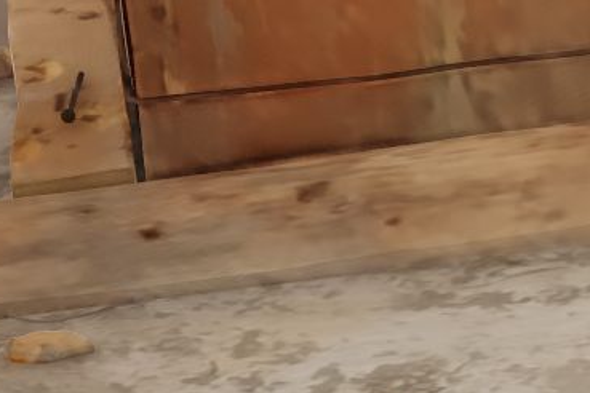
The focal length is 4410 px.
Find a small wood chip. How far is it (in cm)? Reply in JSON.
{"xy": [55, 347], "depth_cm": 174.2}
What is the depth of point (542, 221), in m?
1.821
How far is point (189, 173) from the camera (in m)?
1.835
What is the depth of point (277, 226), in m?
1.812
